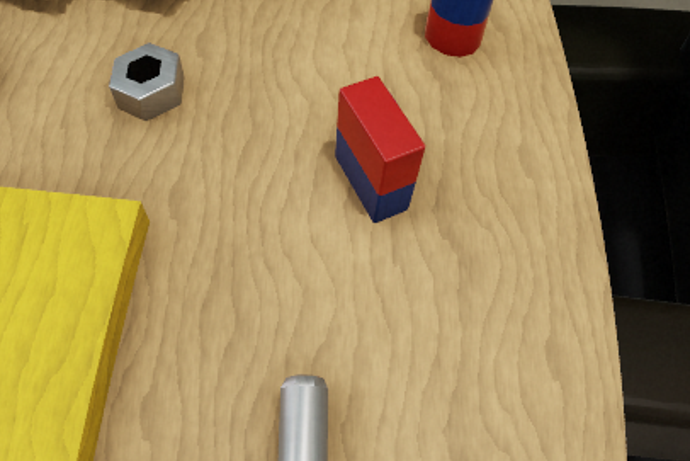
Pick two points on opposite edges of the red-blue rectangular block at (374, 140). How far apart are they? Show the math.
True size ~ 3.7 cm
Opposite edges: (343, 86), (409, 202)
Size in pixels = sqrt((409 - 343)**2 + (202 - 86)**2) = 133 px
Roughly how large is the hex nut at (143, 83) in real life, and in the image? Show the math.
True size ~ 2.4 cm
Opposite edges: (114, 97), (181, 66)
Size in pixels = sqrt((181 - 114)**2 + (97 - 66)**2) = 74 px
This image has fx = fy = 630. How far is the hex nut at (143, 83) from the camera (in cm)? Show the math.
Depth = focal length * true size / size in pixels = 630 * 2.4 / 74 = 20.4 cm
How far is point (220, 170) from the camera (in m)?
0.186
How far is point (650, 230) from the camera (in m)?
0.516
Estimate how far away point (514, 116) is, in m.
0.194
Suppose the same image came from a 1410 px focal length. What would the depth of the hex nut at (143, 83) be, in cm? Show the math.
Depth = focal length * true size / size in pixels = 1410 * 2.4 / 74 = 45.7 cm
